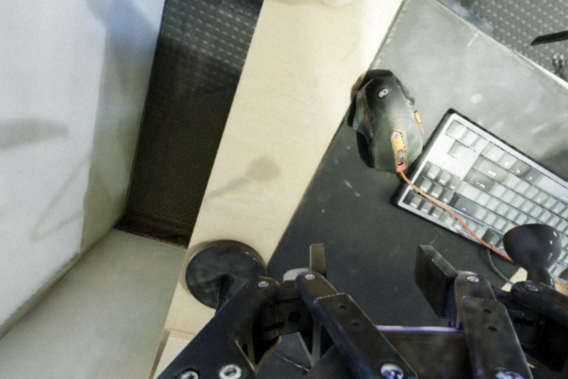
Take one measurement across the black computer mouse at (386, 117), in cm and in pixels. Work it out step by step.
Real size ≈ 11.6 cm
Opposite edges: (368, 82), (411, 164)
Size in pixels = √((411 − 368)² + (164 − 82)²) = 93 px
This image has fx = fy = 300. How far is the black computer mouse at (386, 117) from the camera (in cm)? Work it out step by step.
Distance from the camera = focal length × real size / size in pixels = 300 × 11.6 / 93 = 37.4 cm
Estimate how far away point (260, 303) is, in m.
0.106
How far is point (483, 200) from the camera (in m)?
0.415
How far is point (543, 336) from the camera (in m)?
0.115
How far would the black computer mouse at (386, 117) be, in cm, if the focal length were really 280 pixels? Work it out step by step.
Distance from the camera = focal length × real size / size in pixels = 280 × 11.6 / 93 = 34.9 cm
